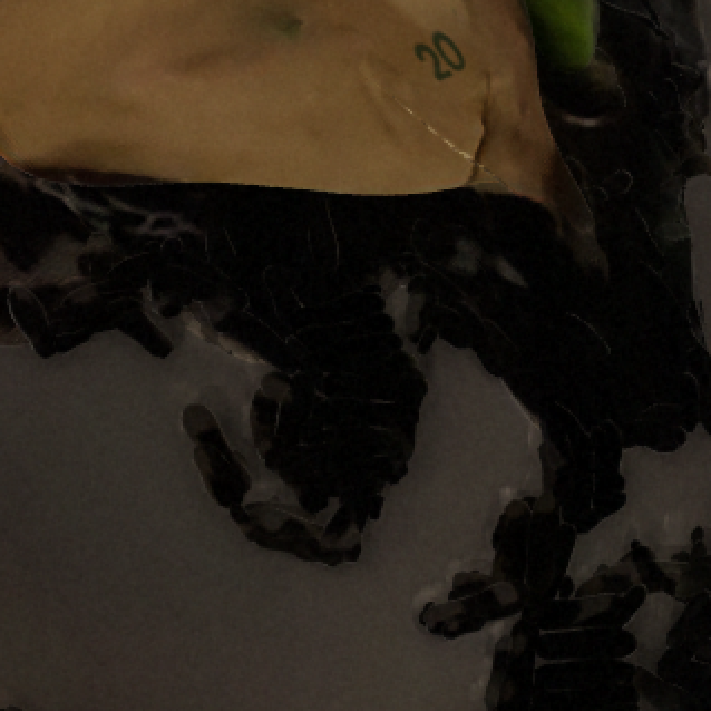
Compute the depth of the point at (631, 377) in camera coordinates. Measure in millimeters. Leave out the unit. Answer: 502
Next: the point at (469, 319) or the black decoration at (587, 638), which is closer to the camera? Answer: black decoration at (587, 638)
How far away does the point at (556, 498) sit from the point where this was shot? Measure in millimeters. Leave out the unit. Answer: 455
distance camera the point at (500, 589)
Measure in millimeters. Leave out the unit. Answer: 420
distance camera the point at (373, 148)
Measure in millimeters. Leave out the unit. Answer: 506
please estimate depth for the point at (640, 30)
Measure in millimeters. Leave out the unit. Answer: 666
